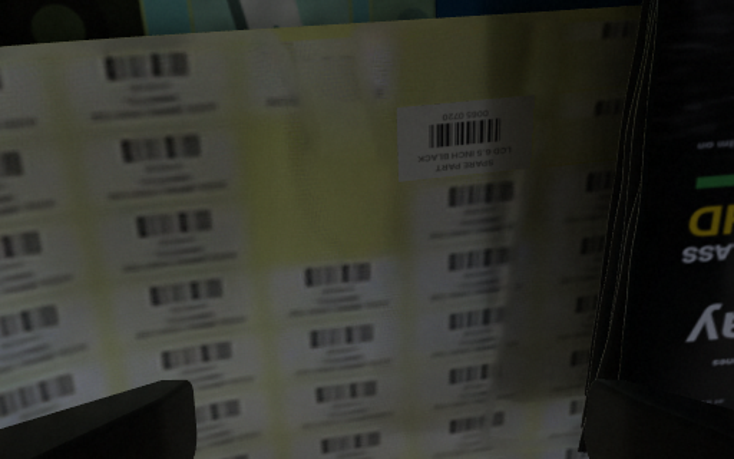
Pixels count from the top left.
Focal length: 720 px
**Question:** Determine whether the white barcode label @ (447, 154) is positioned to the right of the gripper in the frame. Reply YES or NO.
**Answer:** YES

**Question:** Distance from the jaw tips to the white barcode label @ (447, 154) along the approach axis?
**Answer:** 10.8 cm along the approach axis.

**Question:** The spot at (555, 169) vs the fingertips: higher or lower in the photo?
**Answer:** The spot at (555, 169) is higher in the photo.

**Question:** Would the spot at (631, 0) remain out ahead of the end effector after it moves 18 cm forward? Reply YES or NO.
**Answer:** NO

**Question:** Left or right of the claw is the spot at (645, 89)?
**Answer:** The spot at (645, 89)? right.

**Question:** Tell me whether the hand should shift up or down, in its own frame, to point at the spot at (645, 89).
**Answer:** It's up.

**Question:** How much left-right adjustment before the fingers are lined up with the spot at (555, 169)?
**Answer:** Maybe 5.1 cm to the right.

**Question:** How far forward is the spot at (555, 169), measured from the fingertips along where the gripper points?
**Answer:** The spot at (555, 169) is 11.5 cm ahead.

